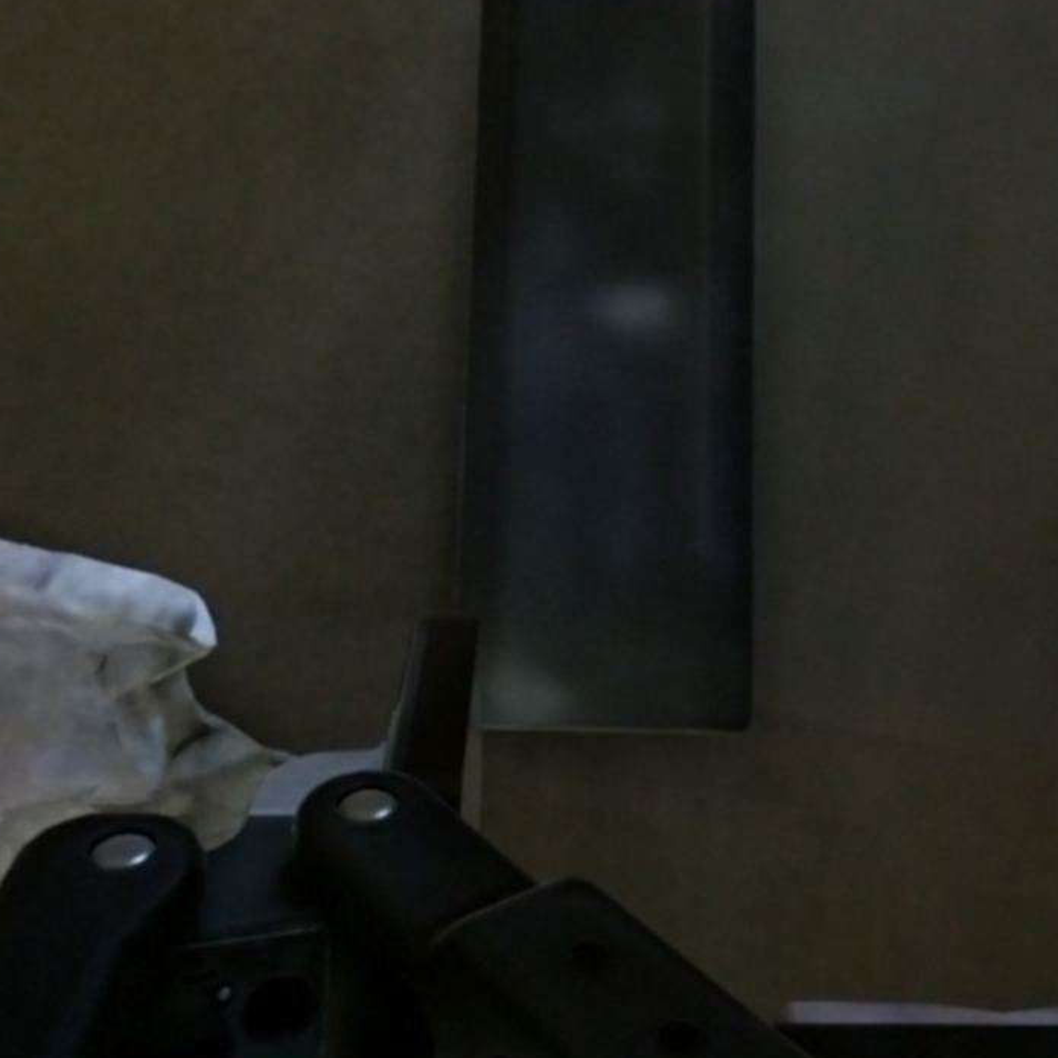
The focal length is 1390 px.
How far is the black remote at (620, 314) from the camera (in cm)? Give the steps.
Actual size: about 5.2 cm
Endpoints: (467, 314), (755, 315)
Size in pixels = sqrt((755 - 467)^2 + (315 - 314)^2) = 288 px
Distance from the camera = focal length * actual size / size in pixels = 1390 * 5.2 / 288 = 25.1 cm
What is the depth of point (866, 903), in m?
0.276
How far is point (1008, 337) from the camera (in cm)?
29.0
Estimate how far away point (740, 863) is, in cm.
27.9
